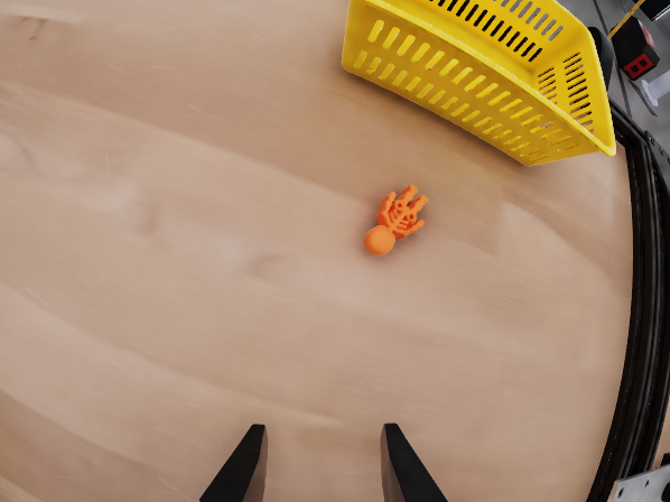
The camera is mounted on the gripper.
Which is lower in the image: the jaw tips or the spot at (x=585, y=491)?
The spot at (x=585, y=491).
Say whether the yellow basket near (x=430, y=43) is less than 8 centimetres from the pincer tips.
Nope.
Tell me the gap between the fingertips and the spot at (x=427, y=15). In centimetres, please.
24.1 centimetres.
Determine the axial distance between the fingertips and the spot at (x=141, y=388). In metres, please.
0.017 metres.
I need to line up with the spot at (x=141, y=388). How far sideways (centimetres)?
Left 7.2 centimetres.
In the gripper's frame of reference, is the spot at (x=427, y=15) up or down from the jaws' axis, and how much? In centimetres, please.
Up 15.0 centimetres.
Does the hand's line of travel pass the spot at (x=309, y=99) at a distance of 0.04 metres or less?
Nope.
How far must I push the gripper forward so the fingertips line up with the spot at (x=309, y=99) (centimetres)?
11.1 centimetres.
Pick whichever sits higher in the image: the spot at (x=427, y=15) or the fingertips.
The spot at (x=427, y=15).
